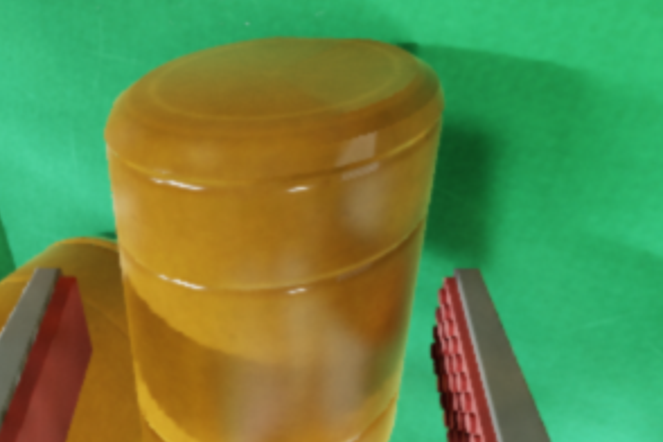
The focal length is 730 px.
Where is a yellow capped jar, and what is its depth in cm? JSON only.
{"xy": [305, 172], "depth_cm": 11.3}
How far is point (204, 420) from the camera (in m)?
0.138
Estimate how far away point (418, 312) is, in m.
0.181
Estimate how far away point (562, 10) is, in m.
0.140
